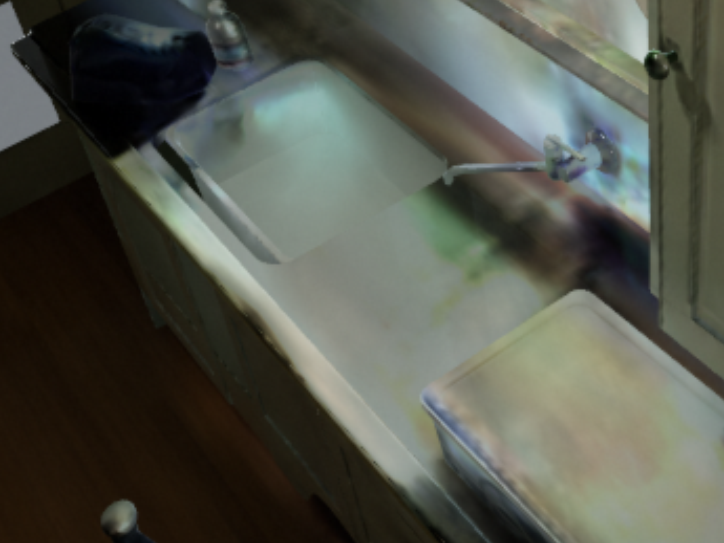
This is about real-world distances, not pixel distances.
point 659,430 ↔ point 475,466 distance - 0.24 metres.
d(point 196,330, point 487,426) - 1.35 metres.
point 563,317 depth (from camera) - 1.75 metres.
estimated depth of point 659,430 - 1.59 metres.
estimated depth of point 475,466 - 1.65 metres.
